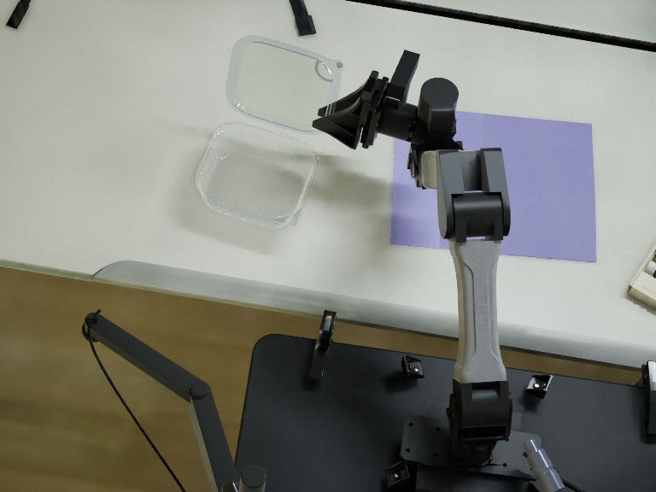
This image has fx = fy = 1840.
The camera is separated from the transparent container at [237, 169] by two hundred ninety-three centimetres.
From where the picture was taken, point [347, 247] is about two hundred eighty-eight centimetres away.
From where the picture was taken, point [640, 137] is about three hundred three centimetres away.
The segment joining point [623, 480] and the transparent container at [237, 169] has a length of seventy-eight centimetres.
The distance separating point [32, 96] and point [291, 349] is roughly sixty-two centimetres.
